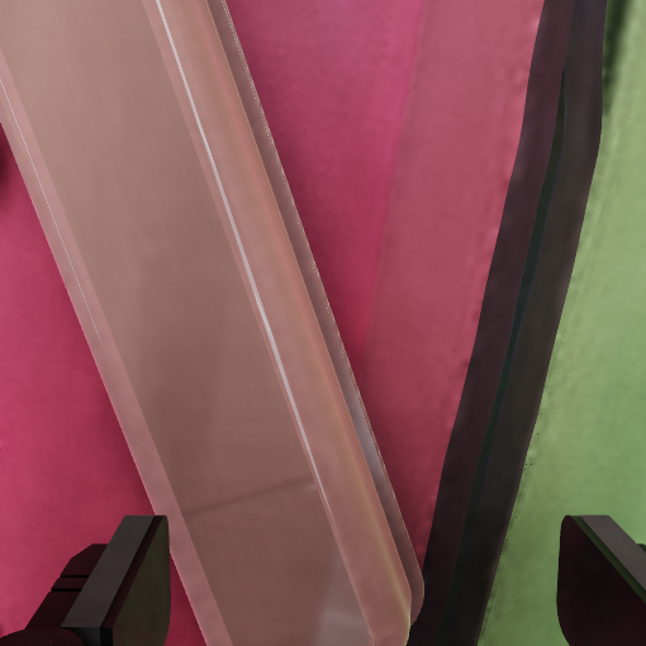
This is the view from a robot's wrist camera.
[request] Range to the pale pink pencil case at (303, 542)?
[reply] 14.8 cm
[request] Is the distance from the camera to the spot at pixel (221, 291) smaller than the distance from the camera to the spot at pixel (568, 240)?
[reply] Yes
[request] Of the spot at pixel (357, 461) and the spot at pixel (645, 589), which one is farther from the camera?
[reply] The spot at pixel (357, 461)
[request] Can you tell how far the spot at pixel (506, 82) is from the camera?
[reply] 15.6 cm
